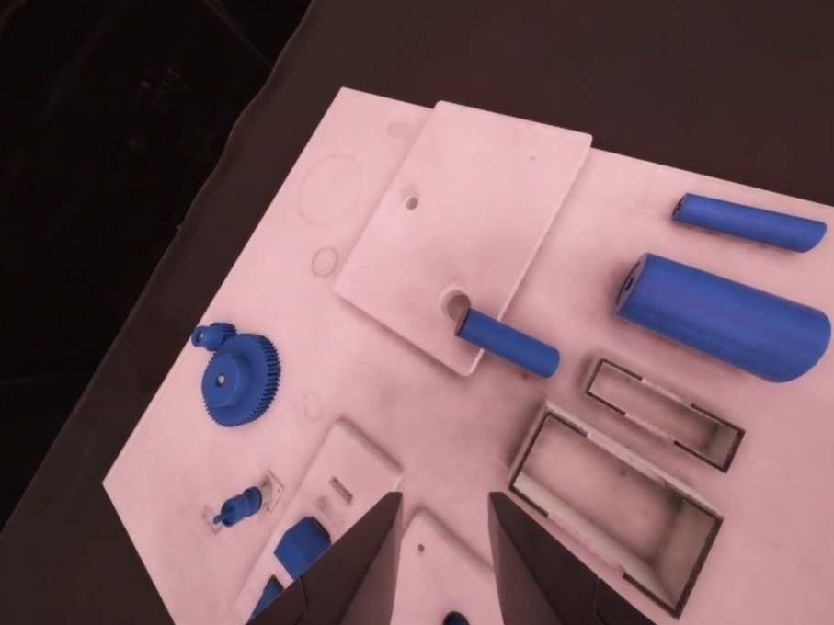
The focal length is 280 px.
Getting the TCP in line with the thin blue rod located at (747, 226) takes 13.6 cm right and 9.2 cm up.
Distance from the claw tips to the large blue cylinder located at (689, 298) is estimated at 11.6 cm.
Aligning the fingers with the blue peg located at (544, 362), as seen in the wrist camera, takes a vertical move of 3.0 cm up.
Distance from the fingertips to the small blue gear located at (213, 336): 21.3 cm.
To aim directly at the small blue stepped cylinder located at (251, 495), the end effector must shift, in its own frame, down.
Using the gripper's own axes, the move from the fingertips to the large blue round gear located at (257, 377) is 12.7 cm left, 0.9 cm up and 11.5 cm forward.
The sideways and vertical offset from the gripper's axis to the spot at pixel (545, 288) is 5.8 cm right and 6.7 cm up.
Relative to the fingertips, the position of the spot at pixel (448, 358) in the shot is higher.
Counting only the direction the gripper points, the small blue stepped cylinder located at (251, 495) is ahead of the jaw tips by 9.5 cm.
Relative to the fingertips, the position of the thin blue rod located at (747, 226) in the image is higher.
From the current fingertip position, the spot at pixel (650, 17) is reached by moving 13.5 cm right, 24.4 cm up and 7.9 cm forward.
